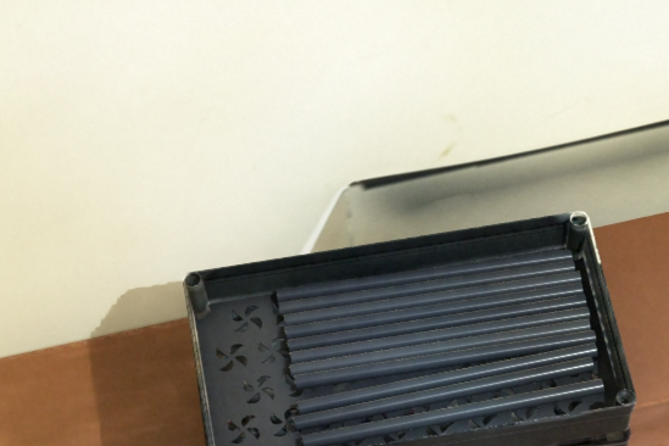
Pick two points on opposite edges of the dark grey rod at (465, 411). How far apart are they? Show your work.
Actual span ≈ 25.6 cm
Edges: (302, 443), (604, 385)
Span in the image = sqrt((604 - 302)^2 + (443 - 385)^2) = 308 px
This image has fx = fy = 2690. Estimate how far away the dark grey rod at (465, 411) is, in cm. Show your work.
Depth = focal length * actual span / span in the image = 2690 * 25.6 / 308 = 223.6 cm
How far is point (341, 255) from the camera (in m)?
2.291
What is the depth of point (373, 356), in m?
2.263
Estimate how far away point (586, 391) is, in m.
2.234
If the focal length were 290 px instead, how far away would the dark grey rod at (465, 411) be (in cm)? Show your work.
Depth = focal length * actual span / span in the image = 290 * 25.6 / 308 = 24.1 cm
